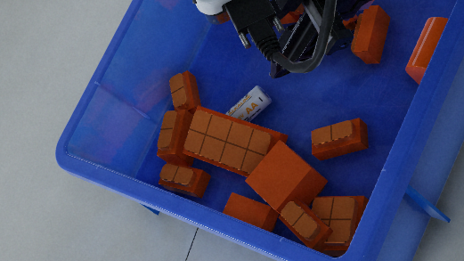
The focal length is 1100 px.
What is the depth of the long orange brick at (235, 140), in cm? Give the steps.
True span: about 3.2 cm
Edge pixels: (226, 169), (242, 120)
Span in pixels = sqrt((242 - 226)^2 + (169 - 120)^2) = 52 px
Distance from the camera = focal length * true span / span in pixels = 1100 * 3.2 / 52 = 67.7 cm
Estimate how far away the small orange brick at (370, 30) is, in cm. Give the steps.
True span: about 3.5 cm
Edge pixels: (363, 61), (377, 5)
Span in pixels = sqrt((377 - 363)^2 + (61 - 5)^2) = 58 px
Distance from the camera = focal length * true span / span in pixels = 1100 * 3.5 / 58 = 66.4 cm
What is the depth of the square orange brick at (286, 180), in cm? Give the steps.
True span: about 3.2 cm
Edge pixels: (267, 203), (305, 160)
Span in pixels = sqrt((305 - 267)^2 + (203 - 160)^2) = 57 px
Distance from the camera = focal length * true span / span in pixels = 1100 * 3.2 / 57 = 61.8 cm
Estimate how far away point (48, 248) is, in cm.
77.0
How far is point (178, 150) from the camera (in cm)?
70.6
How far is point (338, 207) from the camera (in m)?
0.610
